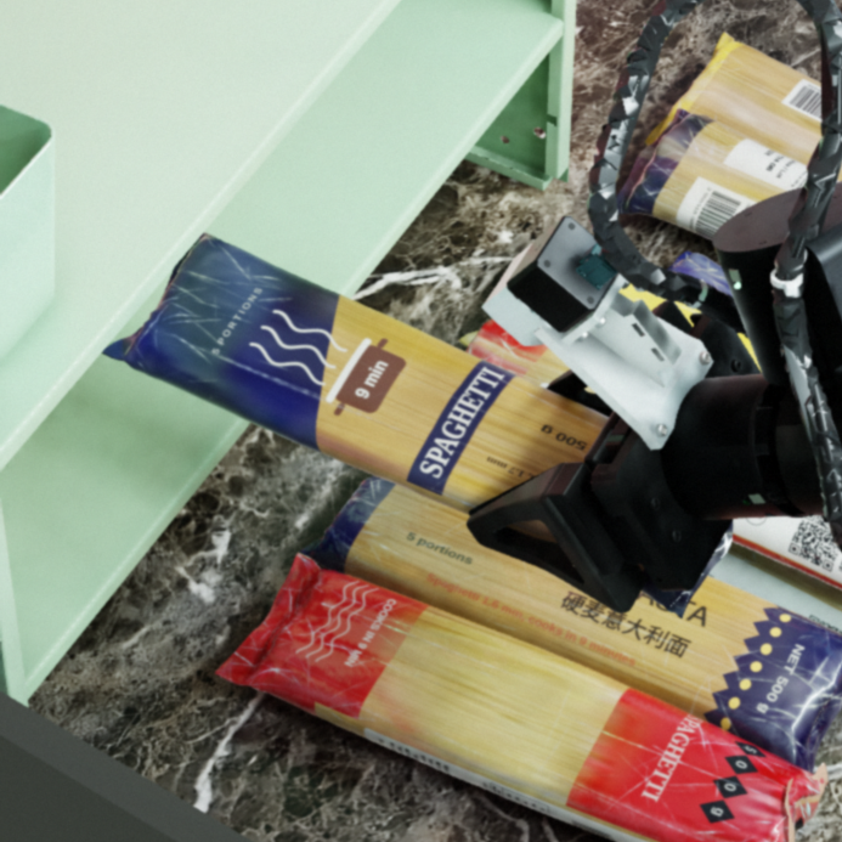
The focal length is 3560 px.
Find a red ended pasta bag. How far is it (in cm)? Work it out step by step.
Pixel: (574, 756)
Edges: (264, 619), (796, 833)
Apparent size = √((796 - 264)² + (833 - 619)²) = 573 px
Actual size ≈ 27.0 cm
Depth = focal length × actual size / apparent size = 3560 × 27.0 / 573 = 167.7 cm
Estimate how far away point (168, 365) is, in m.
1.516
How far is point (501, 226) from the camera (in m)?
1.862
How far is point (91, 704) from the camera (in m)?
1.658
